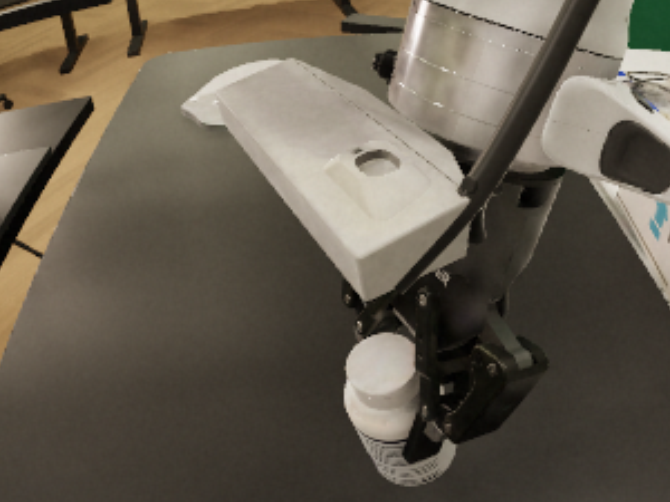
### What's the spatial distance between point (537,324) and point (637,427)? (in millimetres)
approx. 141 mm

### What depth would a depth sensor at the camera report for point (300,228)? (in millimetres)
approx. 685 mm

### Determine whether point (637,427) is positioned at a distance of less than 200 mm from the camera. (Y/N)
N

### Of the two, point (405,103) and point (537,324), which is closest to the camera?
point (405,103)

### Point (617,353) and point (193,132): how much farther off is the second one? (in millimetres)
approx. 382 mm

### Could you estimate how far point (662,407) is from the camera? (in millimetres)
approx. 459 mm

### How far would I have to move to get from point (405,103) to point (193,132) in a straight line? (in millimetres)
approx. 722 mm

